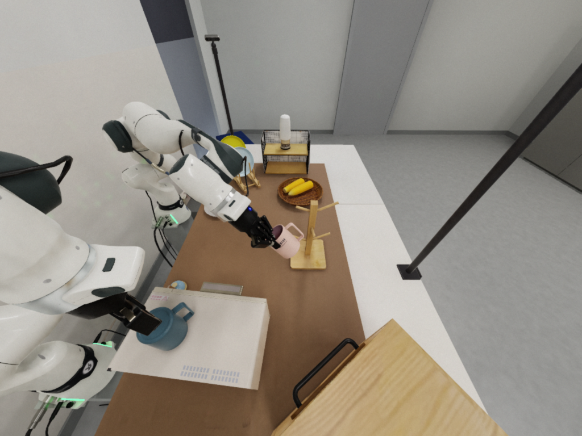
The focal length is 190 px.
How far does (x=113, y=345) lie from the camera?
74.4cm

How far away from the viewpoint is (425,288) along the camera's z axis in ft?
5.19

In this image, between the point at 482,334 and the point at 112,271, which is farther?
the point at 482,334

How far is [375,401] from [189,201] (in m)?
2.11

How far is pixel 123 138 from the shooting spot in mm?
635

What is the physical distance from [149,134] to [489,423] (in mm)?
973

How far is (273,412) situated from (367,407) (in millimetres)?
376

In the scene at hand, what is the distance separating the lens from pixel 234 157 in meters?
0.54

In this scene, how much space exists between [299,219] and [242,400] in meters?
0.76

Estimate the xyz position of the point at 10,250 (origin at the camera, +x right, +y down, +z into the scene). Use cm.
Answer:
(-26.6, 3.0, 18.3)

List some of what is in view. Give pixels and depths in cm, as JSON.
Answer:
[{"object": "white toaster oven", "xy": [237, 319], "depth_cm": 54.6}, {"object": "pink mug", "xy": [287, 250], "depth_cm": 62.9}, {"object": "wooden mug stand", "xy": [310, 260], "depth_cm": 88.7}, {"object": "wooden shelf", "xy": [280, 157], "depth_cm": 147.5}, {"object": "blue mug", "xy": [165, 340], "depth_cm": 44.7}]

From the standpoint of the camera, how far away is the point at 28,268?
198 millimetres

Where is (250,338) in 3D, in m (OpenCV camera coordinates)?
(-0.109, 0.322, 0.516)

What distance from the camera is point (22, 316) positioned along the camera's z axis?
464 millimetres

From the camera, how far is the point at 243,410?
22.02 inches

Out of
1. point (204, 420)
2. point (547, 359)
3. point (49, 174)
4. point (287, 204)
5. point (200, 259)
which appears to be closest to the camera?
point (49, 174)

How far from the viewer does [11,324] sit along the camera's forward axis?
1.468 ft

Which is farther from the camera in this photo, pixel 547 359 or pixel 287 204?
pixel 547 359
